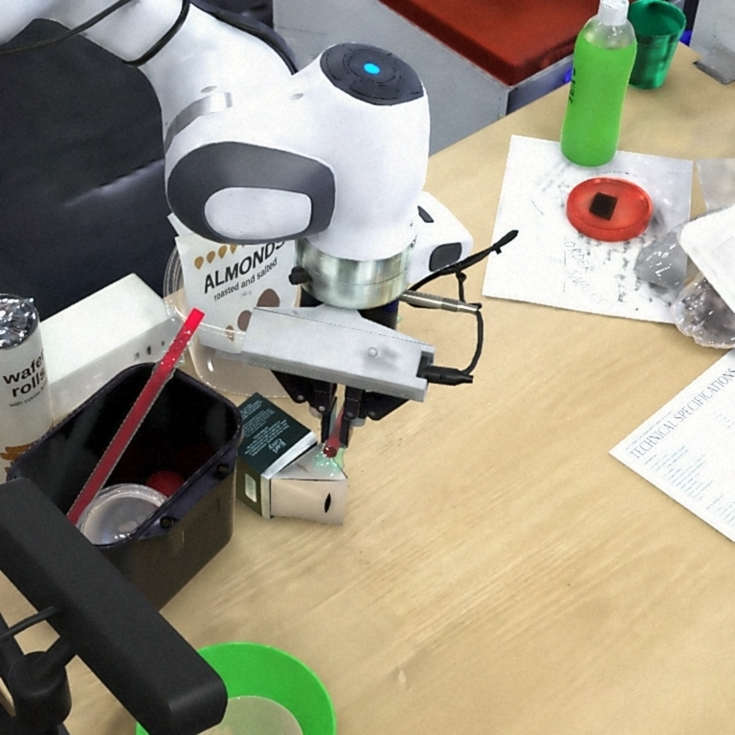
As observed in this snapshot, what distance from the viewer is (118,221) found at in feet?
9.37

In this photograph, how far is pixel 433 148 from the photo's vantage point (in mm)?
2530

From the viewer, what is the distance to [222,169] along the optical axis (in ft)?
3.38

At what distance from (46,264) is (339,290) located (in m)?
1.74

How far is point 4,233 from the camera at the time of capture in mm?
2824

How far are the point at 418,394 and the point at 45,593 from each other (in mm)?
401

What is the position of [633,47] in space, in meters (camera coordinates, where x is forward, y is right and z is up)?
(1.733, 0.288, 0.348)

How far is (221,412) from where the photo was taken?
1368 mm

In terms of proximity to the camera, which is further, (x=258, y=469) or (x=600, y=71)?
(x=600, y=71)

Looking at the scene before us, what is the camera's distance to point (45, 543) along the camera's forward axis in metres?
0.77

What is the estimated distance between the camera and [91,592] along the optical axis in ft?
2.46

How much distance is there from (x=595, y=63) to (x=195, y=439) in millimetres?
643

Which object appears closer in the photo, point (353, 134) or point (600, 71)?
point (353, 134)

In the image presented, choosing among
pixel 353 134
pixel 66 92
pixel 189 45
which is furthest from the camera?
pixel 66 92

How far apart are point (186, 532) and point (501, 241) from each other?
37.4 centimetres

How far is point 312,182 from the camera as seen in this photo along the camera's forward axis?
1039 mm

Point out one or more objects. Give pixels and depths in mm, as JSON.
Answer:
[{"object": "red stick", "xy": [326, 459], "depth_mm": 1257}, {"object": "green drink bottle", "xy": [595, 58], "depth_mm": 1729}, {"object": "red disc", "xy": [628, 216], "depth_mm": 1768}]

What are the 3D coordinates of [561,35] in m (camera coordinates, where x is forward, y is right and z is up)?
(2.328, 0.283, 0.484)
